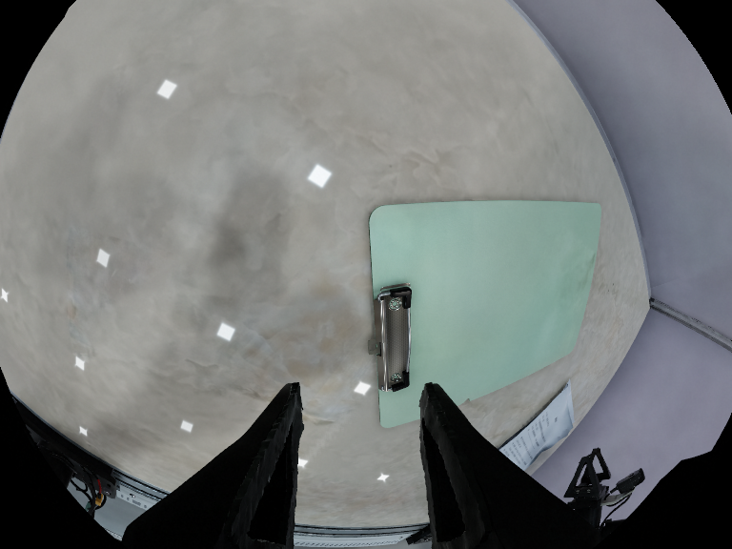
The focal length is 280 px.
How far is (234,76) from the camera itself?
133mm

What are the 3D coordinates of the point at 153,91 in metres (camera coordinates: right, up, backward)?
(-0.144, 0.124, -0.118)

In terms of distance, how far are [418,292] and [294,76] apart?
18.2cm

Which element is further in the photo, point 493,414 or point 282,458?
point 493,414

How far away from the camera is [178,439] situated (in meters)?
0.201

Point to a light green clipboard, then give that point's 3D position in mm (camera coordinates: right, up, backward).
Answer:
(434,295), at (55, -17, -217)

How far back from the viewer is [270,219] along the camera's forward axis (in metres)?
0.170

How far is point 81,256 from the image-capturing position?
13.2 centimetres

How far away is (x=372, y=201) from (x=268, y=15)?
0.161 meters

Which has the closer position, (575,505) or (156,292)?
(156,292)

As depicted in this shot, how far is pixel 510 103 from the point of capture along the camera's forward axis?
7.33 inches

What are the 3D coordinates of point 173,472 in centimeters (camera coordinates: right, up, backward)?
(-23.2, -23.9, -21.3)

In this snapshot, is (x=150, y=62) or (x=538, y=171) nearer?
(x=150, y=62)

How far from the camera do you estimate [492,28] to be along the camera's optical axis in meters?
0.159

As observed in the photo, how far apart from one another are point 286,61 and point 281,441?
0.205m

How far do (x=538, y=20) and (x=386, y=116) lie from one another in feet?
0.826

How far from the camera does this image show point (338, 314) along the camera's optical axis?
20.4 centimetres

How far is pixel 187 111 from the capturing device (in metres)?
0.132
